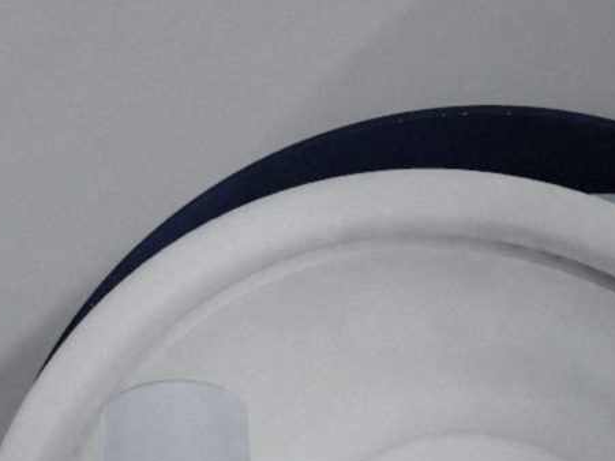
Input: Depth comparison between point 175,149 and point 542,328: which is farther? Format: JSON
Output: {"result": "point 175,149"}
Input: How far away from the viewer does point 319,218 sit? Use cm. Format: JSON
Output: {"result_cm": 24.2}
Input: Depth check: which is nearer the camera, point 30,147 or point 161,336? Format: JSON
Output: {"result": "point 161,336"}
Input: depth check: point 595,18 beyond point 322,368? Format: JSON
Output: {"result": true}
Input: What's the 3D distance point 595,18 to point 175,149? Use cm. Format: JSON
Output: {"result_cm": 10.9}
